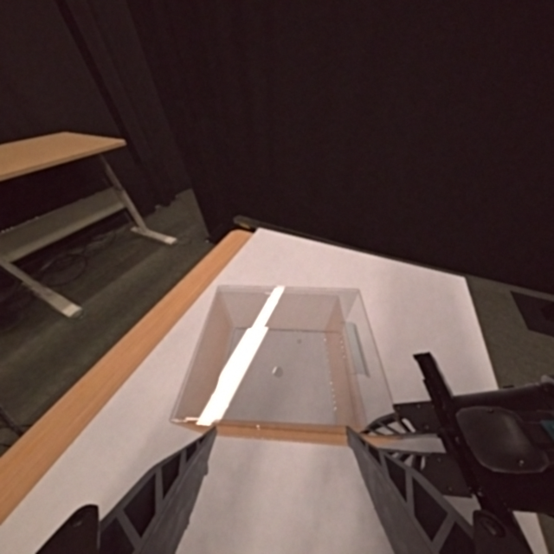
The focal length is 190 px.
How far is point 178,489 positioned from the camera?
76 millimetres

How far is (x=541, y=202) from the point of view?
3.013 feet

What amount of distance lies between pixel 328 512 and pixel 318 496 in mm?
14

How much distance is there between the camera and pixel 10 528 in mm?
196

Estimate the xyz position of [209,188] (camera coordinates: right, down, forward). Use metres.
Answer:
(-0.542, -0.707, 1.537)

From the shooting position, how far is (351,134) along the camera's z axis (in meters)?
1.059

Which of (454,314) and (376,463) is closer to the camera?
(376,463)

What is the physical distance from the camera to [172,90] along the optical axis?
1.076 metres

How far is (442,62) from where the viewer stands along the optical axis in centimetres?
77.6

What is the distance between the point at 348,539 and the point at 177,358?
0.289 m

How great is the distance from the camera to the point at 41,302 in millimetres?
1234

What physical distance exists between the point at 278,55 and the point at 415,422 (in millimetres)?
1473

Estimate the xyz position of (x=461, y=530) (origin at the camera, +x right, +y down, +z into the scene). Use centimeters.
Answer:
(5.9, 8.1, 6.2)

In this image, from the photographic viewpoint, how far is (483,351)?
0.313m

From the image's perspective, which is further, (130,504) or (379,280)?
(379,280)

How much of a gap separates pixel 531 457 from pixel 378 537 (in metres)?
0.192

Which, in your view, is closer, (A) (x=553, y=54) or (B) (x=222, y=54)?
(A) (x=553, y=54)
